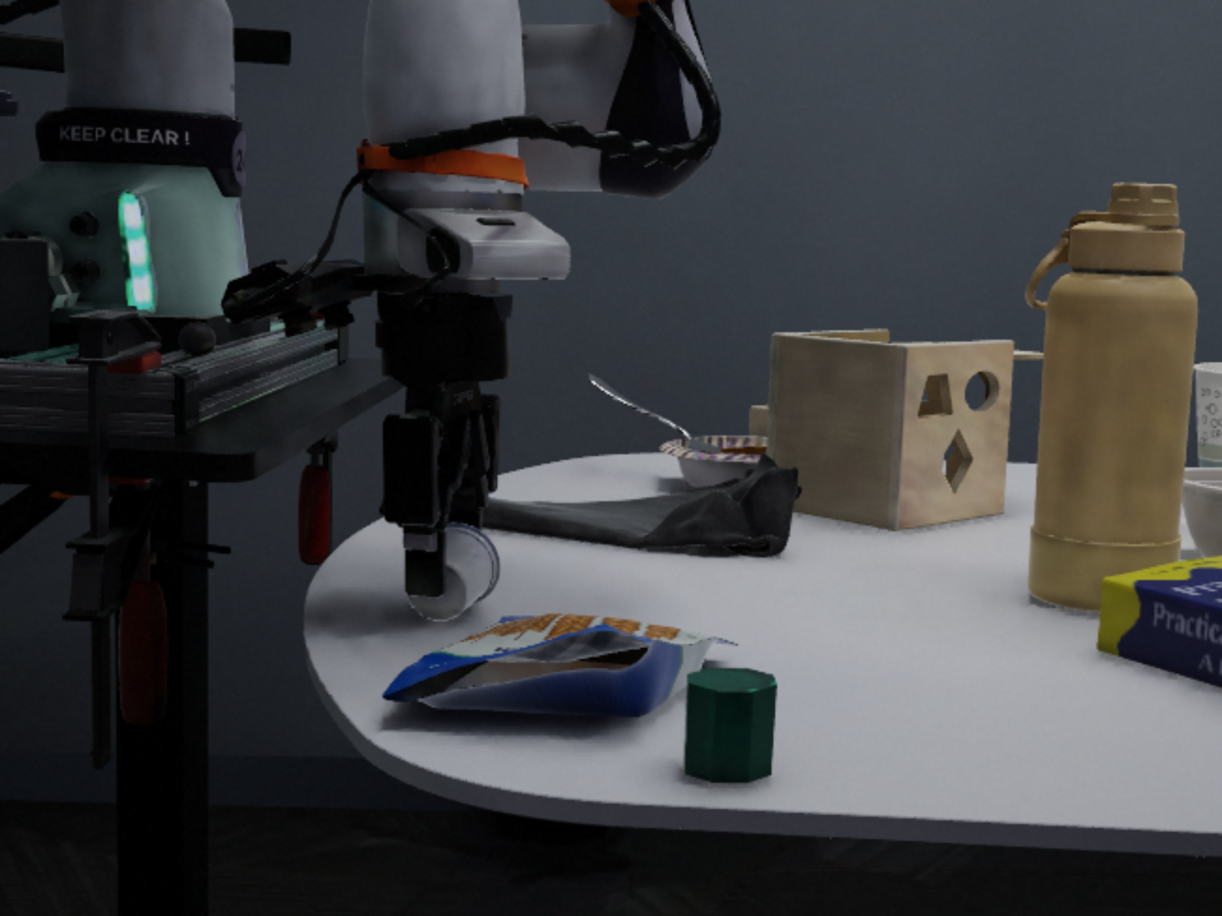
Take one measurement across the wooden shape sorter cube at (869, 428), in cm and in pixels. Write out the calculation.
Real size ~ 19.3 cm
Endpoints: (768, 421), (1007, 439)
Size in pixels = sqrt((1007 - 768)**2 + (439 - 421)**2) = 240 px
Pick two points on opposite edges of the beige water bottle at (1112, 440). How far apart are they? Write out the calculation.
Real size ~ 8.9 cm
Endpoints: (1038, 435), (1186, 445)
Size in pixels = sqrt((1186 - 1038)**2 + (445 - 435)**2) = 148 px
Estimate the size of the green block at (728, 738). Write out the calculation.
Real size ~ 5.1 cm
Endpoints: (727, 782), (732, 668)
Size in pixels = sqrt((732 - 727)**2 + (782 - 668)**2) = 114 px
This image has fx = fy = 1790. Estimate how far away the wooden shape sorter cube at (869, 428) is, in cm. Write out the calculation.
Depth = focal length * real size / size in pixels = 1790 * 19.3 / 240 = 143.9 cm
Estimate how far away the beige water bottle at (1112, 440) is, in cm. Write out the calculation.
Depth = focal length * real size / size in pixels = 1790 * 8.9 / 148 = 107.6 cm
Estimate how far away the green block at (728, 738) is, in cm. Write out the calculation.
Depth = focal length * real size / size in pixels = 1790 * 5.1 / 114 = 80.1 cm
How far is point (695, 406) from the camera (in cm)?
281.0
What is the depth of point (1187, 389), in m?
1.088
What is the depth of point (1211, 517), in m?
1.229
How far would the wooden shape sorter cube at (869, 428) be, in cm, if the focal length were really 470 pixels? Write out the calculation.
Depth = focal length * real size / size in pixels = 470 * 19.3 / 240 = 37.8 cm
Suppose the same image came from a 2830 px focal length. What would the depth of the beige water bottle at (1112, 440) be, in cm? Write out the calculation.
Depth = focal length * real size / size in pixels = 2830 * 8.9 / 148 = 170.2 cm
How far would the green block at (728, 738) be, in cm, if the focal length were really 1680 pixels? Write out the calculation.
Depth = focal length * real size / size in pixels = 1680 * 5.1 / 114 = 75.2 cm
